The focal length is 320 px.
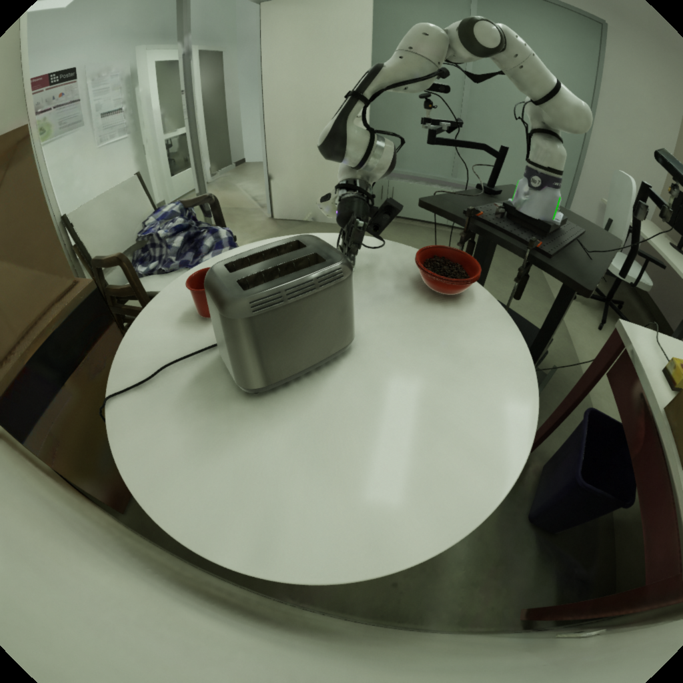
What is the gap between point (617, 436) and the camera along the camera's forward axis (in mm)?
832

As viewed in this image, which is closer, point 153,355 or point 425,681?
point 425,681

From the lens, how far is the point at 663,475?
420 mm

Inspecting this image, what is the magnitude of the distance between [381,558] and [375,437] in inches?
7.28

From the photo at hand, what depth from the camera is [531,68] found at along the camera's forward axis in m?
0.454

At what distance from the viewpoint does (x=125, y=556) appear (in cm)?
35.2

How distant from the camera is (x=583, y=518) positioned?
75.4 cm

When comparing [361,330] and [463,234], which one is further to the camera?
[463,234]

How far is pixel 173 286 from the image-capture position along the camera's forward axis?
2.456 ft

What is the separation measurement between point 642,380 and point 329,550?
0.858 metres

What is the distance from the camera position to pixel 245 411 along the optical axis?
0.491 m

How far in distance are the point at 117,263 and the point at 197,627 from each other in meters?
1.046

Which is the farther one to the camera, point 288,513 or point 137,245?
point 137,245

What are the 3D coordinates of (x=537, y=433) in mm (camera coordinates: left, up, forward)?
(-838, -393, 1131)

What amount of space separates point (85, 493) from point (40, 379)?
733mm

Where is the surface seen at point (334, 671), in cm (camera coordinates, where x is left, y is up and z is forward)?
(0.7, -32.1, 18.5)

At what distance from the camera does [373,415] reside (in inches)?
19.42
